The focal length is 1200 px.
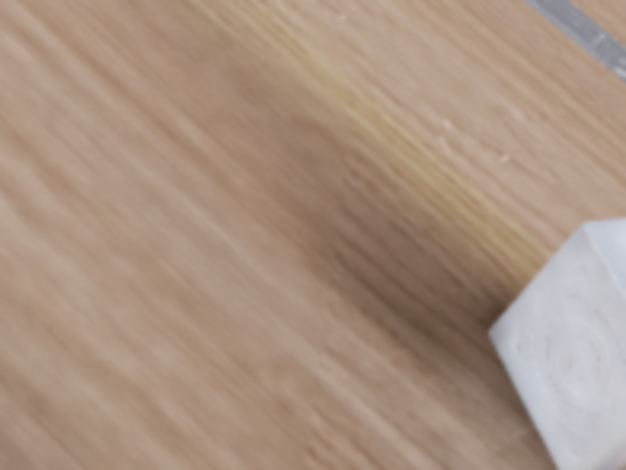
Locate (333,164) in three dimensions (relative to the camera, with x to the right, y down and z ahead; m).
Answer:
(0.006, -0.021, 0.353)

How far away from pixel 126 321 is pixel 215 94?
3.45 inches

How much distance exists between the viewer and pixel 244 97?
35.5cm

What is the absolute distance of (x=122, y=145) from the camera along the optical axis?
0.33 m

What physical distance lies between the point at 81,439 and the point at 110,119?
97 mm

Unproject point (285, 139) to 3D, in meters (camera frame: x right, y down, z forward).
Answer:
(-0.008, -0.028, 0.351)

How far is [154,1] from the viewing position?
14.42 inches

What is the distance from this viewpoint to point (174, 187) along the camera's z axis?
0.32m

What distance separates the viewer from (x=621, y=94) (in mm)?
437

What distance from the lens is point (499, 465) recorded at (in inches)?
12.12

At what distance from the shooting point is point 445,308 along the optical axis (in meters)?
0.33

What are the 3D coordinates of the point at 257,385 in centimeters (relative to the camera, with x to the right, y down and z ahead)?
(-1.3, 3.6, 29.4)

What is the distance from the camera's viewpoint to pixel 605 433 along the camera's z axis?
11.70 inches

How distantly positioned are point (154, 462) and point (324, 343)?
5.8 centimetres

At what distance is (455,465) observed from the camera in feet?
0.99
